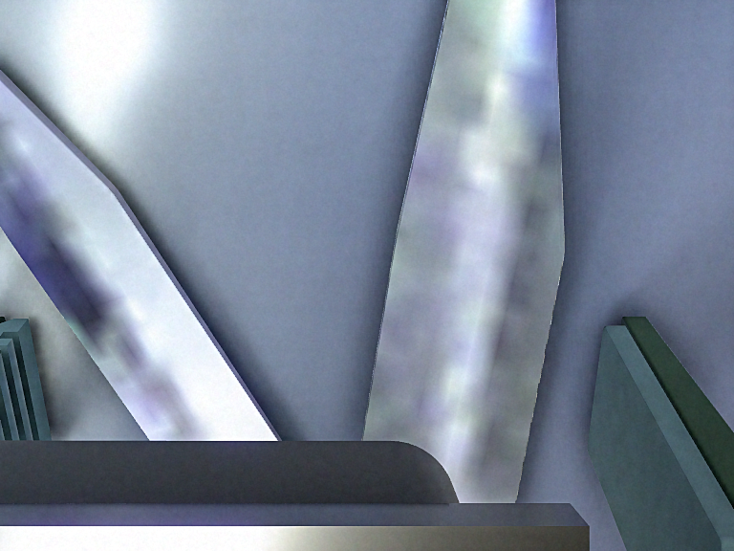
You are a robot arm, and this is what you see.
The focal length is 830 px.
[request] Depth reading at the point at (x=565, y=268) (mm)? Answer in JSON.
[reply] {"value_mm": 121}
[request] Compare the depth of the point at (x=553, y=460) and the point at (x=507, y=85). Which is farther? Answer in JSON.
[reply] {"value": "point at (x=553, y=460)"}
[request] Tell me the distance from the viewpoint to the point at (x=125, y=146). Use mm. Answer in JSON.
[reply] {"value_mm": 114}
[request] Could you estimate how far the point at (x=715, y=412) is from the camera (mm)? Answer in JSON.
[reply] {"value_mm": 100}
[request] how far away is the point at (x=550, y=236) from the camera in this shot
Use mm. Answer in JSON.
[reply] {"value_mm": 103}
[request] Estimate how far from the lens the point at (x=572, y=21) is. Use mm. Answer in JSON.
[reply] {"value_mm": 107}
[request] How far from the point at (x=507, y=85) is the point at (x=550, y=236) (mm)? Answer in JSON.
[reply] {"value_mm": 20}
